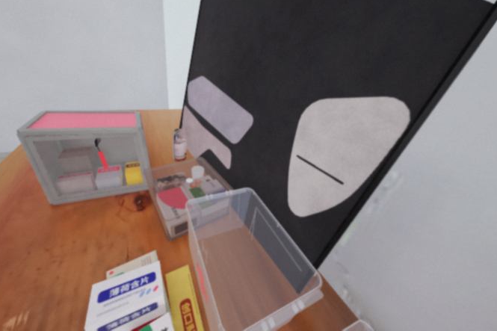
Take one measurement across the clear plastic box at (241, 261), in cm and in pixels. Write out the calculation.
True size ~ 21.9 cm
Edges: (195, 273), (299, 248)
Size in pixels = sqrt((299 - 195)**2 + (273 - 248)**2) = 107 px
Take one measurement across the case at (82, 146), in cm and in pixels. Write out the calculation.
True size ~ 31.1 cm
Edges: (77, 110), (91, 198)
Size in pixels = sqrt((91 - 77)**2 + (198 - 110)**2) = 89 px
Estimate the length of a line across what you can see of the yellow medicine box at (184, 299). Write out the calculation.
True size ~ 5.1 cm
Edges: (169, 303), (195, 297)
Size in pixels = sqrt((195 - 169)**2 + (303 - 297)**2) = 27 px
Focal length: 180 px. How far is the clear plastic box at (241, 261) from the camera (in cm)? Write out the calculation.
Depth = focal length * true size / size in pixels = 180 * 21.9 / 107 = 36.8 cm
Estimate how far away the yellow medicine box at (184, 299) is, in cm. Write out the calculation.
Depth = focal length * true size / size in pixels = 180 * 5.1 / 27 = 34.0 cm
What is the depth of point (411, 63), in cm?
25.9
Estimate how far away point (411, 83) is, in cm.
25.9
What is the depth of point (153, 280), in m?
0.31
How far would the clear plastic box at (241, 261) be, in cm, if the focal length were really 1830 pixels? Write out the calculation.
Depth = focal length * true size / size in pixels = 1830 * 21.9 / 107 = 374.6 cm
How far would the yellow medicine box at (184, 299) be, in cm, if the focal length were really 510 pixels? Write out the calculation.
Depth = focal length * true size / size in pixels = 510 * 5.1 / 27 = 96.3 cm
